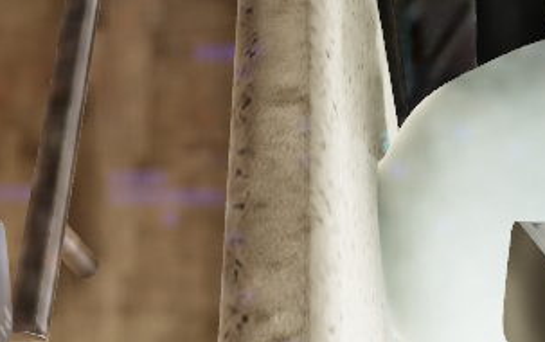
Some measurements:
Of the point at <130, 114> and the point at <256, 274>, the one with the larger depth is the point at <130, 114>.
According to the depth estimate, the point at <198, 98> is 31 cm from the camera.
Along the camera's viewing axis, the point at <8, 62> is 34 cm out.
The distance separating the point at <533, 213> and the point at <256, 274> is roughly 13 cm.
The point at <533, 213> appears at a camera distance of 31 cm.
